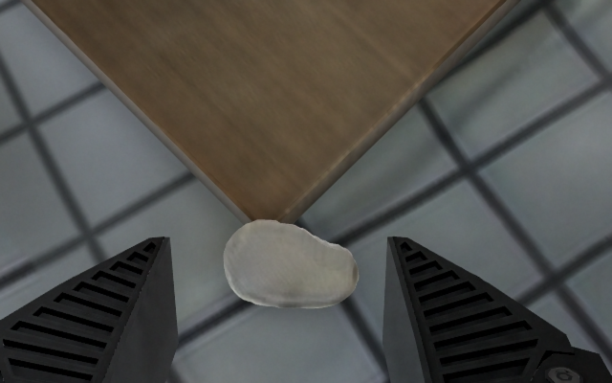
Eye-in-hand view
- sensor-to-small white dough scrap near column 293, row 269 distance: 16.9 centimeters
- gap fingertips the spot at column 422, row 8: 8.5 centimeters
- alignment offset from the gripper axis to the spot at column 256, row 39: 0.7 centimeters left; 4.7 centimeters up
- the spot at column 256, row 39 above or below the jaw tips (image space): above
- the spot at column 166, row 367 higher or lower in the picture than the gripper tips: lower
